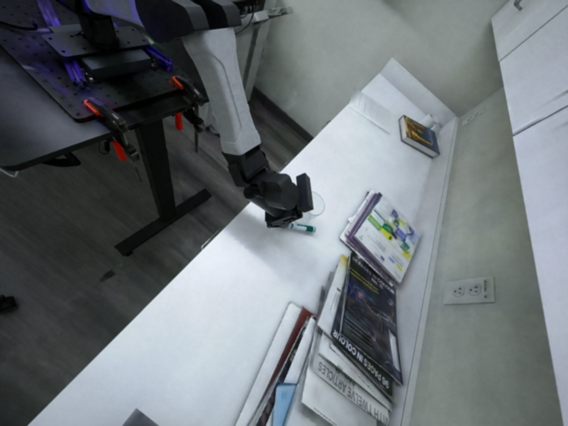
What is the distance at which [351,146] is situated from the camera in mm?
970

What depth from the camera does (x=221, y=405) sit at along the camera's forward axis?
428 mm

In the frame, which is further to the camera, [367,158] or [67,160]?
[367,158]

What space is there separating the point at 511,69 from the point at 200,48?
2.140 feet

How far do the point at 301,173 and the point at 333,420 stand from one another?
0.66 metres

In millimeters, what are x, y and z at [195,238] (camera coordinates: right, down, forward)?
(-575, 164, 1366)

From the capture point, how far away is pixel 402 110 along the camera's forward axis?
4.415 ft

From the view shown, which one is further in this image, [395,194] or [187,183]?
[187,183]

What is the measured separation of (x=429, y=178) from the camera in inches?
43.15

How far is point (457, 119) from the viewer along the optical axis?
4.475 ft

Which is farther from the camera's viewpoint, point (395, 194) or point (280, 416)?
point (395, 194)

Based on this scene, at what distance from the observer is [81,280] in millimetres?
1069

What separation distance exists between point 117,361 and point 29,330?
3.313 feet

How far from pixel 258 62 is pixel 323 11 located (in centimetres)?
55.2

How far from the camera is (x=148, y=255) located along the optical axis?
1.23 metres

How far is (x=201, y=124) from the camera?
63.4 cm

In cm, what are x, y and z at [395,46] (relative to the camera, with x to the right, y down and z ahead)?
(70.9, -105.7, 133.3)
